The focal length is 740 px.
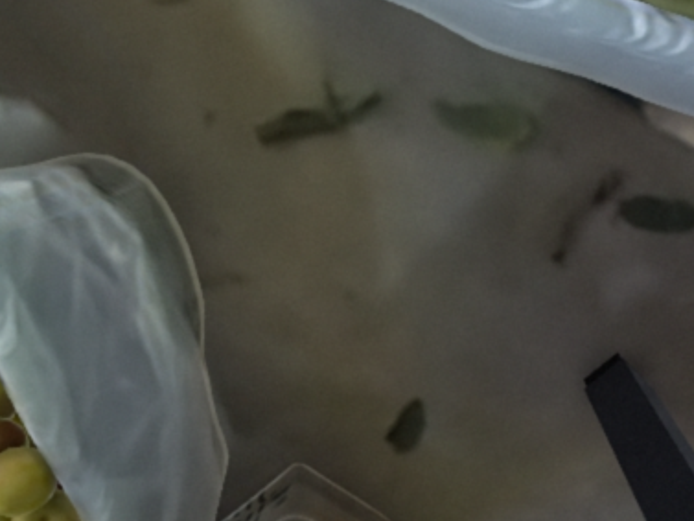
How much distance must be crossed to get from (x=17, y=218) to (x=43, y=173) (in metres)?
0.06

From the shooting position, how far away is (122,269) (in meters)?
0.47

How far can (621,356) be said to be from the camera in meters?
0.62

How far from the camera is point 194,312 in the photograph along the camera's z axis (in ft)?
1.76

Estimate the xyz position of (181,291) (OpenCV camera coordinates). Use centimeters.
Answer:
(-11.6, 2.3, 52.0)

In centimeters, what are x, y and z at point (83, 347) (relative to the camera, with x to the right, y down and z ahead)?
(-15.2, 5.1, 43.0)

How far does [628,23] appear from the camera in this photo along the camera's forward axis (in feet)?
1.02

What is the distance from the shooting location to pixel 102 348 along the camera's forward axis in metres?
0.44

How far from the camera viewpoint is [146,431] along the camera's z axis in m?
0.47

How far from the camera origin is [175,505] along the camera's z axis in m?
0.48

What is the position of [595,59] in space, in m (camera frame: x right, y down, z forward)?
(0.122, -0.098, 0.361)

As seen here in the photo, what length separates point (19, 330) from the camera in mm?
392

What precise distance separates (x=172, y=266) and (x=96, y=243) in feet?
0.23

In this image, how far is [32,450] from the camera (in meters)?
0.41
